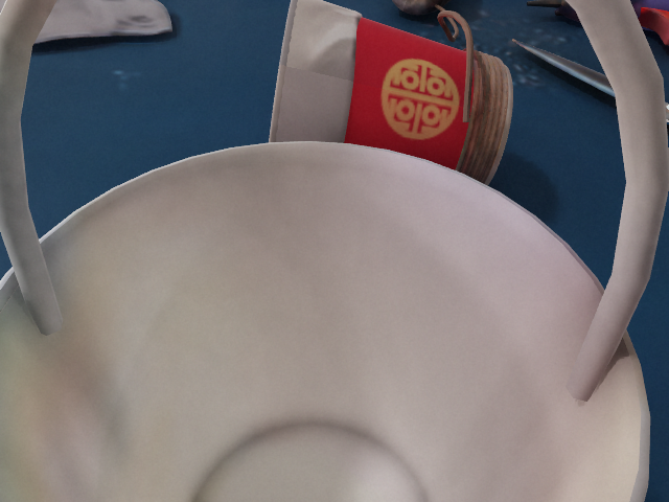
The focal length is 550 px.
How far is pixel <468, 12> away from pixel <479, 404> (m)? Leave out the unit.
0.334
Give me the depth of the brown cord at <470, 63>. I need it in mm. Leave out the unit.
174
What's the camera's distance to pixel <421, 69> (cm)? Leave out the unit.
18.2
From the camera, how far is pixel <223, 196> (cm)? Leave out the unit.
8.9
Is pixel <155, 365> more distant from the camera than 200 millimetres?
nope
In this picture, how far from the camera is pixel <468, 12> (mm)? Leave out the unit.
364
